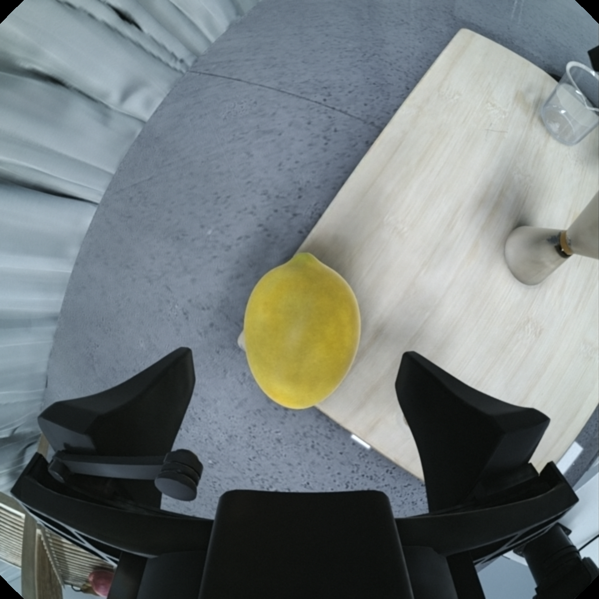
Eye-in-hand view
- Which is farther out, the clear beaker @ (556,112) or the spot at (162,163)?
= spot at (162,163)
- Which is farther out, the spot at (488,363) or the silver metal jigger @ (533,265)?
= spot at (488,363)
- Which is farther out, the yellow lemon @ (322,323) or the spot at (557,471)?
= yellow lemon @ (322,323)
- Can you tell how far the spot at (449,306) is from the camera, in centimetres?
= 16.3
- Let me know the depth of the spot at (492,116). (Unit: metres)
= 0.150
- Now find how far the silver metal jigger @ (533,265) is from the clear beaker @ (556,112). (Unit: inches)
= 5.2
